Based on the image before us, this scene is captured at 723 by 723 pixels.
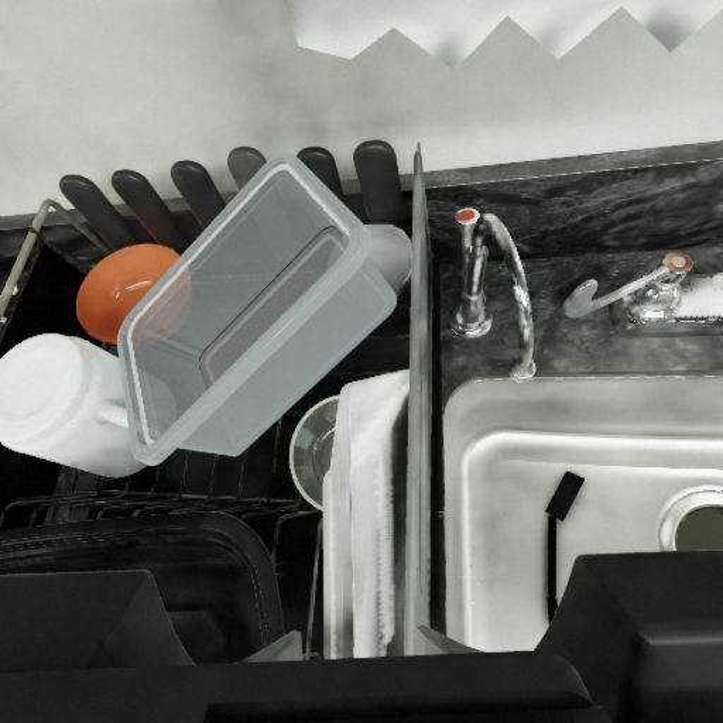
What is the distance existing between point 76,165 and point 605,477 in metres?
0.574

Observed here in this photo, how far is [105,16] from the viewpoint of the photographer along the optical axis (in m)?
0.254

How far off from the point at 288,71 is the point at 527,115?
6.29 inches

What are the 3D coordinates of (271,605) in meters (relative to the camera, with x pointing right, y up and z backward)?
(-0.035, -0.095, -0.172)

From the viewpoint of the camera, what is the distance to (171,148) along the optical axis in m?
0.337

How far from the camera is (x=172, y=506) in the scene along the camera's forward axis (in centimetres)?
28.2

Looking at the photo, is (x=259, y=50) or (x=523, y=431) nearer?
(x=259, y=50)

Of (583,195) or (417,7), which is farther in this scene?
(583,195)

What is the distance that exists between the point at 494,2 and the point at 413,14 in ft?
0.065

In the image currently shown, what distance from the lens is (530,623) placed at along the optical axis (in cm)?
42.3

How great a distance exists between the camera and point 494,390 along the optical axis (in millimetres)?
404

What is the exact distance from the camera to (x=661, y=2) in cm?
10.4

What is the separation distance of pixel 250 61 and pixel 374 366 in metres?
0.236

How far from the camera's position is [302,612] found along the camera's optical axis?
0.318m

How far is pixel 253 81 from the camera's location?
28.4 cm

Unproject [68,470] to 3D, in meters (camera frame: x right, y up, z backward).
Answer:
(-0.225, -0.084, -0.337)

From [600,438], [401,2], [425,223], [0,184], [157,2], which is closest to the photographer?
[401,2]
